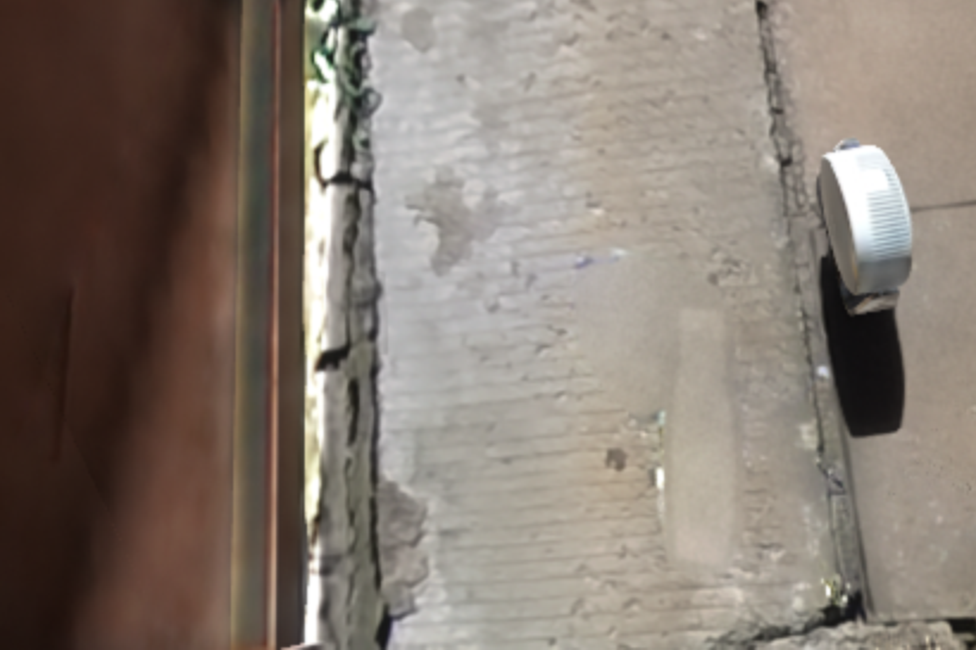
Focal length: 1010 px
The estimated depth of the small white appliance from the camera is 110.2cm.
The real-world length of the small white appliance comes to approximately 20.6cm.
